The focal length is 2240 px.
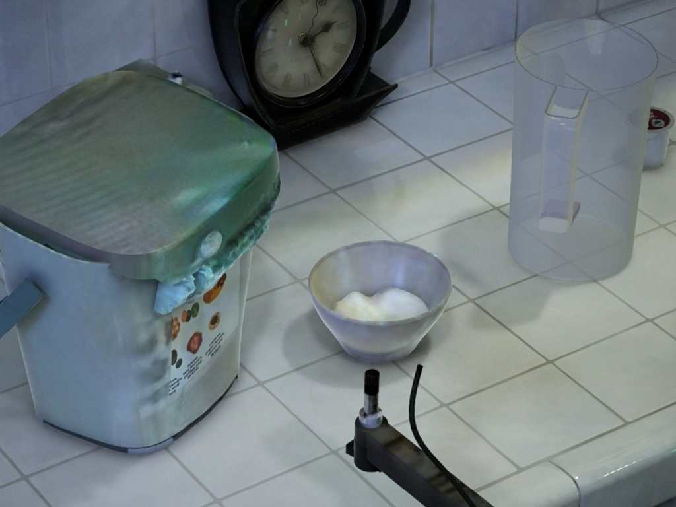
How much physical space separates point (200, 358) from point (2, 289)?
11.10 inches

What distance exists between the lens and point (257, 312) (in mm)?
1981

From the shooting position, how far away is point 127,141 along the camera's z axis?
176.9 centimetres

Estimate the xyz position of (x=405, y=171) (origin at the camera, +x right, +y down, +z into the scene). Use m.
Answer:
(0.065, -0.080, 2.183)

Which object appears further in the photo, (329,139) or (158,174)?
(329,139)

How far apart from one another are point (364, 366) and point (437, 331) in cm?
8.2

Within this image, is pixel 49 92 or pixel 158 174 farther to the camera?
pixel 49 92

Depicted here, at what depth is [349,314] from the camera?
6.368 ft

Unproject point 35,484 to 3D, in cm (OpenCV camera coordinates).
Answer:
(-24.1, 18.4, 178.0)

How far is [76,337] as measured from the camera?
172.8 centimetres

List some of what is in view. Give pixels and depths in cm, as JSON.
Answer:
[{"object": "green-lidded container", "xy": [94, 294], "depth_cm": 168.5}, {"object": "bowl", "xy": [344, 290], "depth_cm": 196.1}, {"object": "translucent plastic pitcher", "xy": [560, 71], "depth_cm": 203.7}]

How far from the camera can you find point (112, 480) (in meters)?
1.784

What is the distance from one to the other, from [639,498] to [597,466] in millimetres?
59

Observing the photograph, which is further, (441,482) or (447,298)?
(447,298)

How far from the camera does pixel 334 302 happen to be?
1.951 meters

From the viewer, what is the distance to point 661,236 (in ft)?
6.850

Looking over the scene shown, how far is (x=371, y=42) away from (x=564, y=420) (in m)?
0.530

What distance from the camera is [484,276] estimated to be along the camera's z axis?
203.0cm
